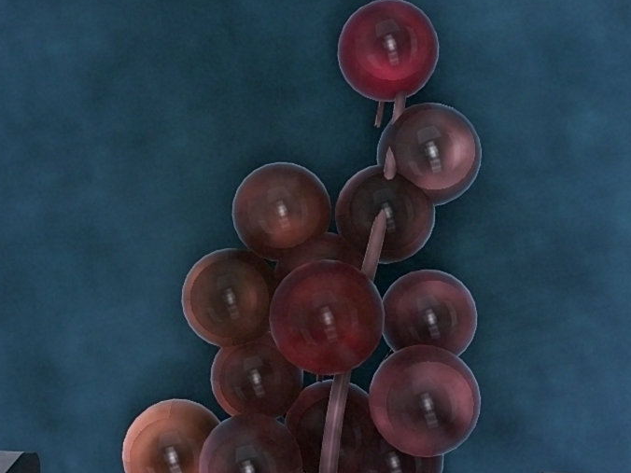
Question: So how far away from us is the grapes at pixel 332,446 in this picture in cm? Roughly is fine.
Answer: Roughly 14 cm from the viewpoint.

Question: Is the spot at 307,296 more distant from the camera than 32 cm? (Y/N)
Answer: N.

Question: Is the spot at 406,354 more distant from the camera than 30 cm? (Y/N)
Answer: N.

Question: What's the camera depth reading for the spot at 292,198 in cm? Roughly is fine.
Answer: Close to 15 cm.

Question: Could you tell me how far apart the grapes at pixel 332,446 and the spot at 317,411 really are in cm? Roughly is fine.
Answer: Roughly 1 cm.

Question: Is the spot at 197,329 more than 40 cm from where the picture was taken? (Y/N)
Answer: N.

Question: What's the depth of the spot at 317,411 in this frame in cm? Roughly is fine.
Answer: It's roughly 15 cm from the lens.

Question: Estimate how far from the lens the spot at 362,56 is. (Unit: cm) Roughly is fine.
Answer: That's 16 cm.

